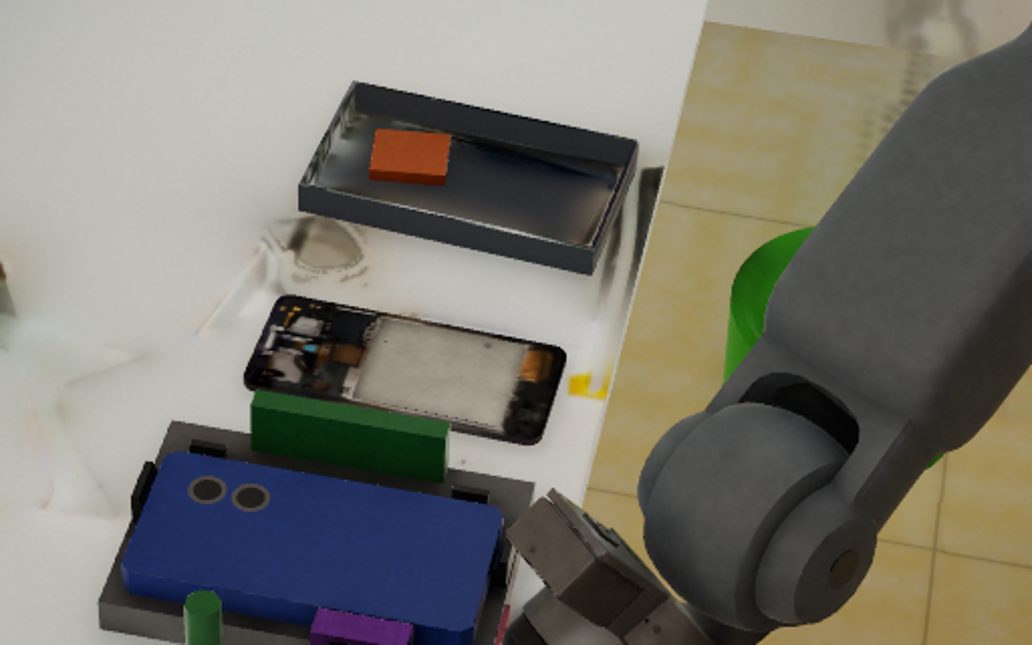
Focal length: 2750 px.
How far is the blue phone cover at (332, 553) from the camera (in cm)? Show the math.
Physical size ≈ 17.3 cm
Edges: (139, 520), (489, 581)
Apparent size = √((489 − 139)² + (581 − 520)²) = 355 px
Distance from the camera = focal length × physical size / apparent size = 2750 × 17.3 / 355 = 134.0 cm
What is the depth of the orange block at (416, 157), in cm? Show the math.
Physical size ≈ 4.4 cm
Edges: (371, 154), (447, 160)
Apparent size = √((447 − 371)² + (160 − 154)²) = 76 px
Distance from the camera = focal length × physical size / apparent size = 2750 × 4.4 / 76 = 159.2 cm
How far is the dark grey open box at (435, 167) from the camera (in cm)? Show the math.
Physical size ≈ 18.1 cm
Edges: (320, 142), (620, 209)
Apparent size = √((620 − 320)² + (209 − 142)²) = 307 px
Distance from the camera = focal length × physical size / apparent size = 2750 × 18.1 / 307 = 162.1 cm
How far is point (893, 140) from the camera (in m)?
1.197
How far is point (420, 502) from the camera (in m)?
1.354
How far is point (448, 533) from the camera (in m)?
1.340
